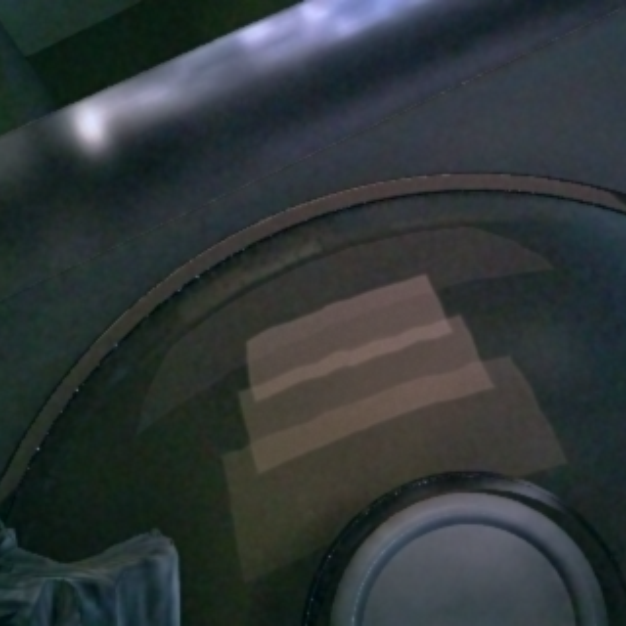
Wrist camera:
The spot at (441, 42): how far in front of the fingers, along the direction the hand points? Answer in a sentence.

The spot at (441, 42) lies ahead of the gripper tips, along the gripper axis, by 2.7 inches.

